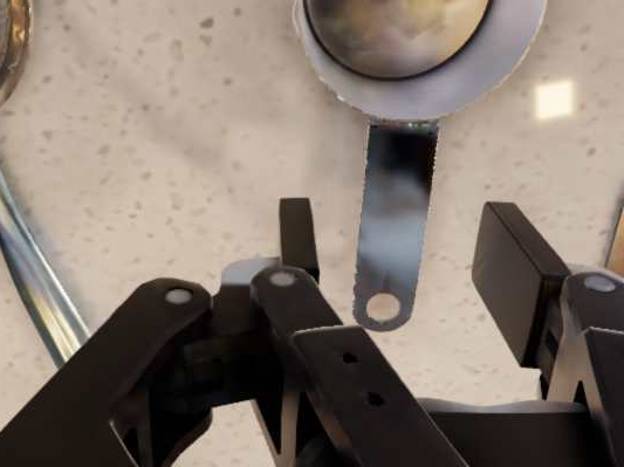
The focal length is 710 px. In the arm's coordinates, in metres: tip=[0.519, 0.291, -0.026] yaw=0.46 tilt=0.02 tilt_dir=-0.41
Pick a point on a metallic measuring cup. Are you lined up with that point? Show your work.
Metallic measuring cup: pixel (477, 39)
Spot straight below the gripper: (381, 213)
Offset right in the image ≈ 0.025 m
Offset up in the image ≈ 0.039 m
Image right, in the arm's axes = (cos(yaw), sin(yaw)) = (cos(0.46), sin(0.46)) = (0.896, 0.444)
Image up, in the arm's axes = (-sin(yaw), cos(yaw)) = (-0.444, 0.896)
Move = offset right × image right + offset up × image up = 0.025 × (0.896, 0.444) + 0.039 × (-0.444, 0.896) = (0.005, 0.046) m
New position = tip + move = (0.519, 0.291) + (0.005, 0.046) = (0.524, 0.337) m
Distance to move = √(0.005² + 0.046²) = 0.046 m
Lined up (within 0.02 m)? 0.046 ≥ 0.02, so no
